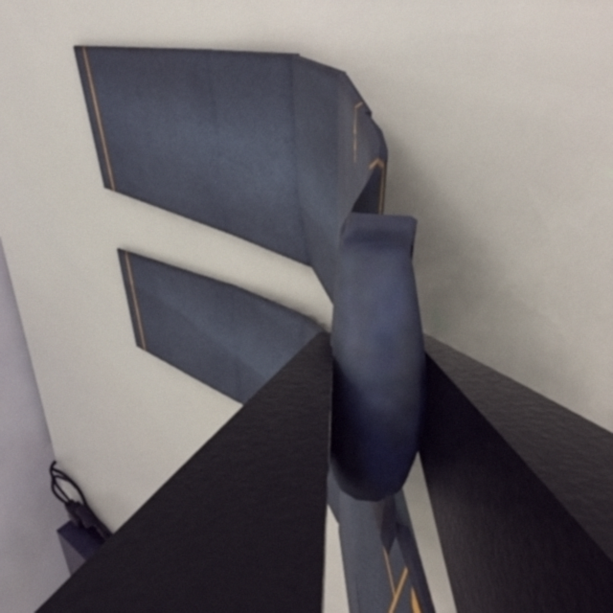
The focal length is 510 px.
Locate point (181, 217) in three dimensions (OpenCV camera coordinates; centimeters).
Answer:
(-10.7, -7.6, 44.1)

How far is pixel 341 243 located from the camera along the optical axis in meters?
0.075

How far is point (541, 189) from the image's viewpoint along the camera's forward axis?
0.256m

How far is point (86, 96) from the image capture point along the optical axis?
0.442 metres

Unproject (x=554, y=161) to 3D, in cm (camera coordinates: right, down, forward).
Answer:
(11.9, -7.0, 24.7)

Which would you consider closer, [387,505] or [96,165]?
[387,505]

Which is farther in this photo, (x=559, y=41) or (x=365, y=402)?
(x=559, y=41)

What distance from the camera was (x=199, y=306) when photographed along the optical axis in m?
0.469

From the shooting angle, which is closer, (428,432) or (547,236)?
(428,432)

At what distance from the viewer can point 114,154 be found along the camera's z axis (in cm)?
45.3

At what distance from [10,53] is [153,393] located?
38.1 centimetres

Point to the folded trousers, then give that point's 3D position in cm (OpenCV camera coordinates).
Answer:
[290,169], at (-1.0, -8.8, 32.9)

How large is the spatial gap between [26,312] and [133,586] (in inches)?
32.72

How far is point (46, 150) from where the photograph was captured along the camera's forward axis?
20.93 inches

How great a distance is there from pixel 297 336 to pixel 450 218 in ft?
0.504

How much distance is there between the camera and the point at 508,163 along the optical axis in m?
0.261

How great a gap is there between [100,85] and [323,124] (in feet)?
0.861

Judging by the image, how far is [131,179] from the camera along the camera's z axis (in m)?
0.452
